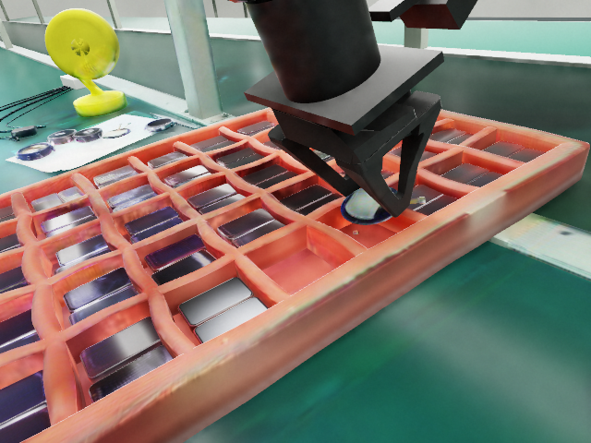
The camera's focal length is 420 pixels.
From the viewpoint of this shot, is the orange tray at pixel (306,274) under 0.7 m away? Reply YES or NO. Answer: YES
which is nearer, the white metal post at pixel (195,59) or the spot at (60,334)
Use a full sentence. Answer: Of the white metal post at pixel (195,59) and the spot at (60,334), the one in front from the camera's view is the spot at (60,334).
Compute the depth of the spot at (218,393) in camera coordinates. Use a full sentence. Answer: The camera sees the spot at (218,393) at a depth of 0.213 m.
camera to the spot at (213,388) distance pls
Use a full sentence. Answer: The spot at (213,388) is at a depth of 0.210 m.
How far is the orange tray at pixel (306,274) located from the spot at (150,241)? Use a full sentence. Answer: Measured point to point, the orange tray at pixel (306,274) and the spot at (150,241) are 0.119 m apart.
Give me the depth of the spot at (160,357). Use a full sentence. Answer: The range from the camera to the spot at (160,357) is 0.228 m.
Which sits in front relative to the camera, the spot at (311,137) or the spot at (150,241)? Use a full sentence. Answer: Between the spot at (150,241) and the spot at (311,137), the nearer to the camera turns out to be the spot at (311,137).
